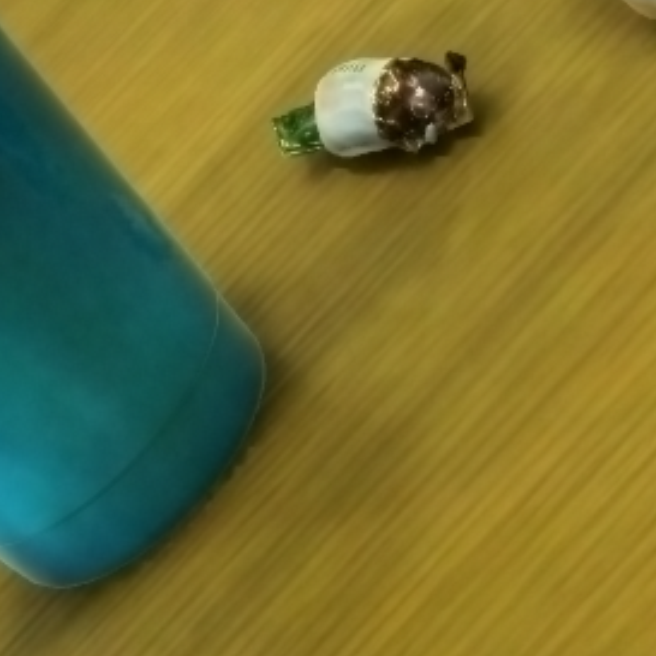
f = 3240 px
i need the depth for the small wrapped mint at pixel x=426, y=97
Answer in cm.
Depth: 61.4 centimeters.
How far into the scene is the spot at pixel x=68, y=253, counting from the camera? Answer in cm.
I'd say 56.2 centimeters.
What is the distance between the camera and the spot at pixel x=565, y=246? Answer in cm.
That's 55.9 centimeters.
Tell me the distance between the camera and the spot at pixel x=517, y=385. Answer in cm.
Approximately 54.0 centimeters.
distance from camera to the spot at pixel x=13, y=344? Answer in cm.
Depth: 55.8 centimeters.
What's the depth to the spot at pixel x=289, y=385? Answer in cm.
Roughly 59.3 centimeters.
How far is the spot at pixel x=565, y=246 located from the small wrapped mint at pixel x=426, y=97? Answer in cm.
Somewhere around 6.6 centimeters.
